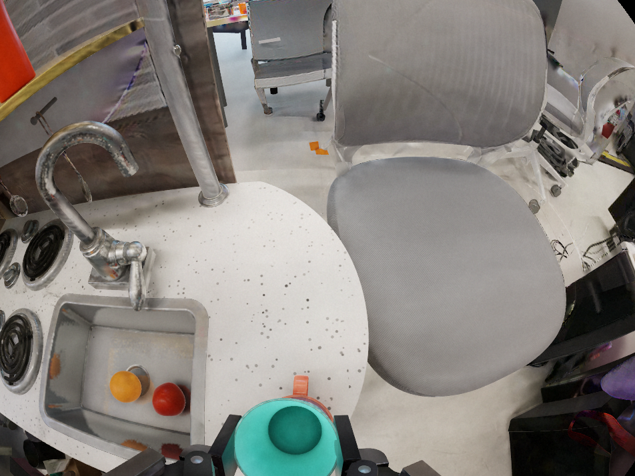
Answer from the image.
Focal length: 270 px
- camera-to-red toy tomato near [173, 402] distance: 23.1 cm
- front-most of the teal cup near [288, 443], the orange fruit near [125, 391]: The teal cup
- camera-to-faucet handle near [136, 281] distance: 23.5 cm
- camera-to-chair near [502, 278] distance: 38.2 cm
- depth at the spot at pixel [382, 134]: 49.0 cm
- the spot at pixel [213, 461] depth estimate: 7.5 cm
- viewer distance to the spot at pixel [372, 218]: 44.1 cm
